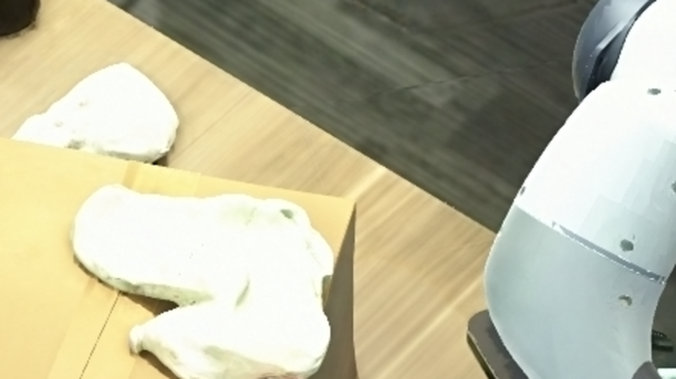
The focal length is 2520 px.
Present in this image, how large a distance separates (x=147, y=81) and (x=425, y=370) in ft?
1.583

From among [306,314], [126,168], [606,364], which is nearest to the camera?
[606,364]

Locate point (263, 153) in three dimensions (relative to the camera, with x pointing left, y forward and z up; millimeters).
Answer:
(79, 2700, 39)

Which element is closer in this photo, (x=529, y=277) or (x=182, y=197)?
(x=529, y=277)

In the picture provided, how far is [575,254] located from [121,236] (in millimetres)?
747

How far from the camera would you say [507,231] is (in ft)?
5.273

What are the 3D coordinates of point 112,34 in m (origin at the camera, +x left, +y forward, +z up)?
(0.252, 2.817, 0.174)

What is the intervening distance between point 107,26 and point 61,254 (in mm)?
614

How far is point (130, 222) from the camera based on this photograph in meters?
2.236

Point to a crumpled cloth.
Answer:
[184, 252]

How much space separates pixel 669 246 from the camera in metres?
1.590

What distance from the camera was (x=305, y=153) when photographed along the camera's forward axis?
2701mm

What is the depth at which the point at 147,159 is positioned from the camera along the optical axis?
2.658 m

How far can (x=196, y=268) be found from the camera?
2.183 meters

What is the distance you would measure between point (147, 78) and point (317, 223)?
53.2 centimetres

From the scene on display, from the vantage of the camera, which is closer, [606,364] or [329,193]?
[606,364]

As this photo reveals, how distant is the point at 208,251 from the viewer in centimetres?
218.1

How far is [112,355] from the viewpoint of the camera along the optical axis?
218.2 centimetres
